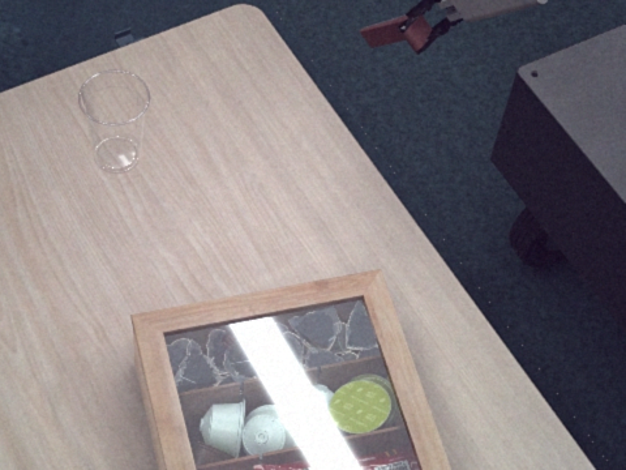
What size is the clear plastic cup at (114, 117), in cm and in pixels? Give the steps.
Real size ≈ 10.8 cm
Edges: (114, 69), (114, 173)
Apparent size = 173 - 69 = 104 px
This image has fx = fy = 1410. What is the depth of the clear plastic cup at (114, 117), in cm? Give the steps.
Distance = focal length · real size / apparent size = 1410 · 10.8 / 104 = 146.4 cm
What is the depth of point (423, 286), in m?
1.36
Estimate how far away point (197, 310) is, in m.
1.24
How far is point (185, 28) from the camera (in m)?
1.54
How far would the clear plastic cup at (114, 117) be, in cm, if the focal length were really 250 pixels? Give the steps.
Distance = focal length · real size / apparent size = 250 · 10.8 / 104 = 26.0 cm
